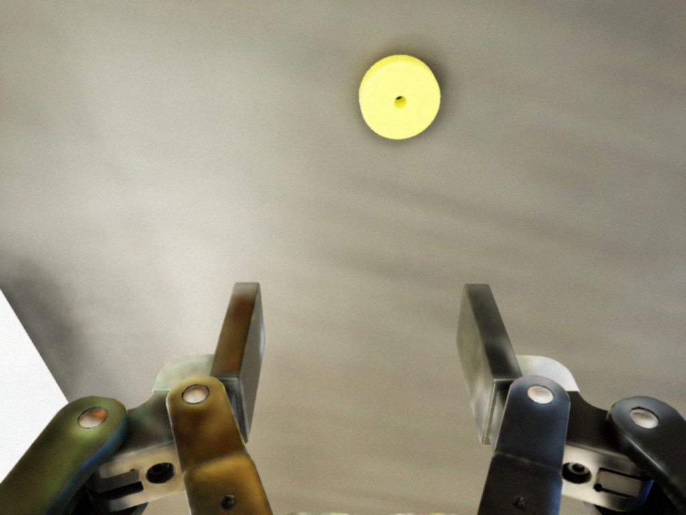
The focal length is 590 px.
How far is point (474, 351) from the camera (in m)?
0.14
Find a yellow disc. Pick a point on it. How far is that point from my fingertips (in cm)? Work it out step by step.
Where the fingertips would meet: at (360, 304), depth: about 16.7 cm
Yellow disc: at (387, 117), depth: about 25.3 cm
Ahead = object depth - fingertip depth = 25.3 - 16.7 = 8.6 cm
Right of the fingertips: about 1.4 cm
Down from the fingertips: about -7.3 cm
Straight-line distance = sqrt(ahead^2 + right^2 + down^2) = sqrt(8.6^2 + 1.4^2 + (-7.3)^2) = 11.4 cm
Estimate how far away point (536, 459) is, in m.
0.10
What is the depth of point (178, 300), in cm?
31.7
